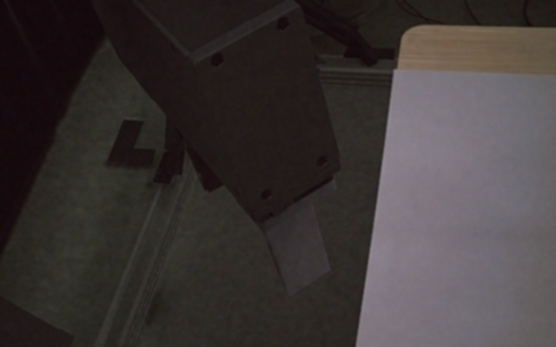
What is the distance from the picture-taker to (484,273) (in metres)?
0.68

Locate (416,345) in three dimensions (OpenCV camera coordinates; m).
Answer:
(0.108, 0.134, 0.645)

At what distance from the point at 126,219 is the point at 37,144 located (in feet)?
0.98

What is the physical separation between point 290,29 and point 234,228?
1.31 m

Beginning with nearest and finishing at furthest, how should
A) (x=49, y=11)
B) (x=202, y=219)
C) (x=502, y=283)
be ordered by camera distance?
(x=502, y=283) < (x=202, y=219) < (x=49, y=11)

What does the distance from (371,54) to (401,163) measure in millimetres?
1006

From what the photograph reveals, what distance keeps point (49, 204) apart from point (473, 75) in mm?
1085

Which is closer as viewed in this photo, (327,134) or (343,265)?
(327,134)

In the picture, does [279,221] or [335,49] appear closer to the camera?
[279,221]

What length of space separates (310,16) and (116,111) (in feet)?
1.60

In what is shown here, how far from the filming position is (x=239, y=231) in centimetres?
157.8

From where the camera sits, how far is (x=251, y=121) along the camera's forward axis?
0.30m

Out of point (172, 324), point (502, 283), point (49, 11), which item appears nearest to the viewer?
point (502, 283)

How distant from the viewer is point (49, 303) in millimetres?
1519

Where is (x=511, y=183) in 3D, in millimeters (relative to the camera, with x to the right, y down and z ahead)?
(209, 9, 741)

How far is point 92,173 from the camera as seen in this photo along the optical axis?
172.8 cm

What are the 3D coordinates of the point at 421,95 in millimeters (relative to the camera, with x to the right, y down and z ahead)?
(144, -78, 828)

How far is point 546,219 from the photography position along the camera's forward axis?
71.0 centimetres

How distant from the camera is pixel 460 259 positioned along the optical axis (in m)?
0.69

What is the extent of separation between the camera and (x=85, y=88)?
1916mm

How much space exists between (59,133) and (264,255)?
592 mm

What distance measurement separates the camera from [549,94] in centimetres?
81.0

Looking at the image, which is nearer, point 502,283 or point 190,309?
point 502,283
